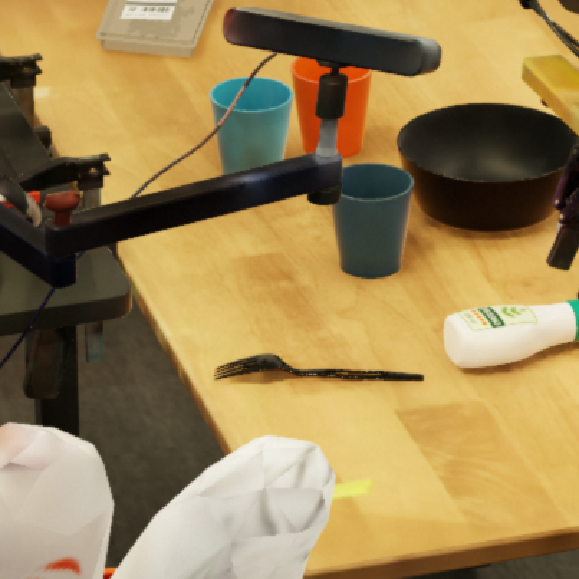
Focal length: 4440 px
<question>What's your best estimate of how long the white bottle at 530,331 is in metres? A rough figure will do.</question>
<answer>About 0.1 meters.</answer>
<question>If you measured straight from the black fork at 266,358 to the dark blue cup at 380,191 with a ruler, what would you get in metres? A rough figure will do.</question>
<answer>About 0.3 meters.</answer>
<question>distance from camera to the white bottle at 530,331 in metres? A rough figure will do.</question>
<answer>The camera is 3.8 meters from the white bottle at 530,331.</answer>
